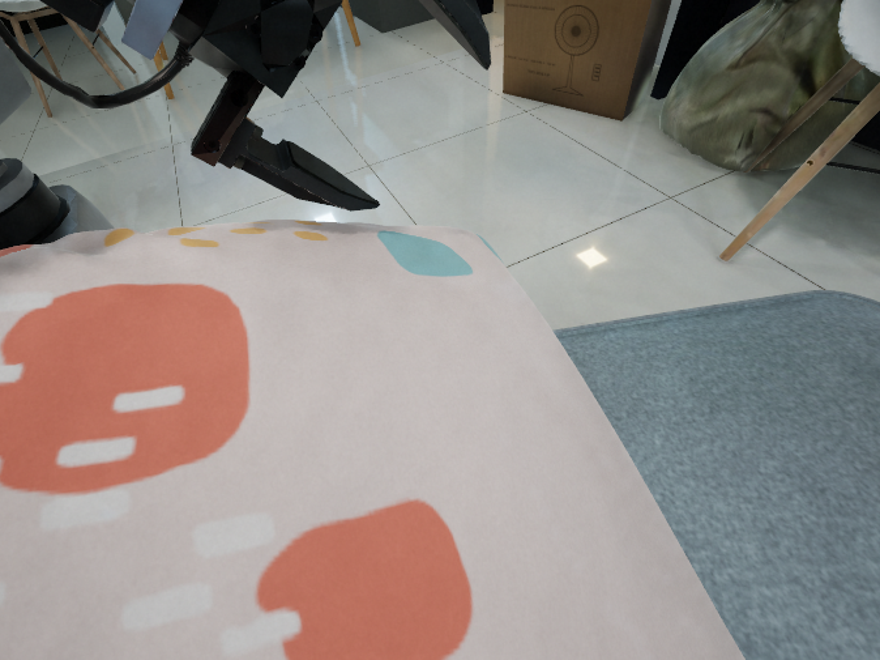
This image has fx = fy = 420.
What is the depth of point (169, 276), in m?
0.152
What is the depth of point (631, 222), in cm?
102.9
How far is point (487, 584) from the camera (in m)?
0.127
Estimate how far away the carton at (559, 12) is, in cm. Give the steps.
True size ≈ 49.0 cm
Opposite edges: (504, 0), (661, 37)
Size in the image = √((661 − 504)² + (37 − 0)²) = 161 px
Depth = focal length × true size ÷ size in the image = 420 × 49.0 ÷ 161 = 127.8 cm
